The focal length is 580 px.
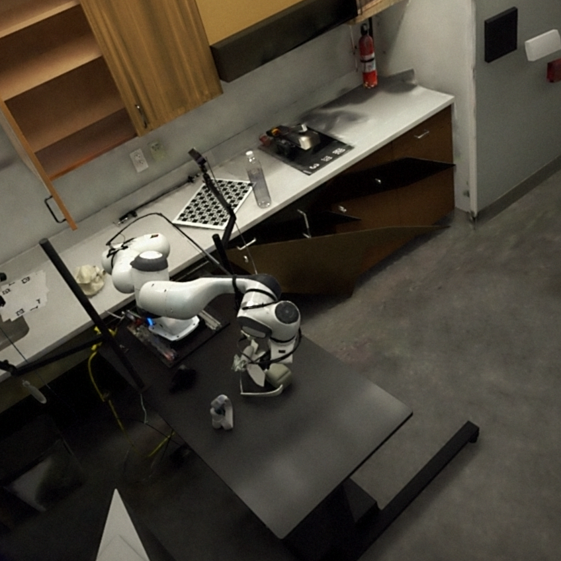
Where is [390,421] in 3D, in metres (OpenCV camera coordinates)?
(0.347, 0.442, 1.815)

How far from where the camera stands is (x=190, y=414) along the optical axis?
2018 mm

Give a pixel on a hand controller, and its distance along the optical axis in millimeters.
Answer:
[217, 402], 1858 millimeters

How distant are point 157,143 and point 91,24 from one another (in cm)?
80.9

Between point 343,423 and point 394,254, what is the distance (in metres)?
2.001

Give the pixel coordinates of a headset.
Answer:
(274,374)

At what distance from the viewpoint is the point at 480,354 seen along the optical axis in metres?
2.959

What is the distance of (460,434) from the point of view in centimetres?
254.7

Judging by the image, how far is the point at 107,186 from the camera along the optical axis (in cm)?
296.6

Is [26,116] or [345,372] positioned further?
[26,116]

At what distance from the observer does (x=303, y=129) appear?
2.968m

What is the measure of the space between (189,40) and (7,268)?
139.6 cm

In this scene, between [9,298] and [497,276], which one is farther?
[497,276]

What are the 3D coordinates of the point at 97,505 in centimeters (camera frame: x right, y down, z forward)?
(-89.9, 110.7, 281.9)

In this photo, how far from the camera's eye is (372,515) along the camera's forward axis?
2.343 meters

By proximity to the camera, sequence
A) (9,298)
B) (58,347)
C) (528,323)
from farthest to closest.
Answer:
(528,323) > (9,298) > (58,347)

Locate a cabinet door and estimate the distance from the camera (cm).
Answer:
[141,18], 236.0 cm

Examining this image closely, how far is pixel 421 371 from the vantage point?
9.731ft

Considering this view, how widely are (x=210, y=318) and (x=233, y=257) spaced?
22.35 inches

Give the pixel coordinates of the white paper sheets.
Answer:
[14,292]

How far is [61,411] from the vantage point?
3.176 metres
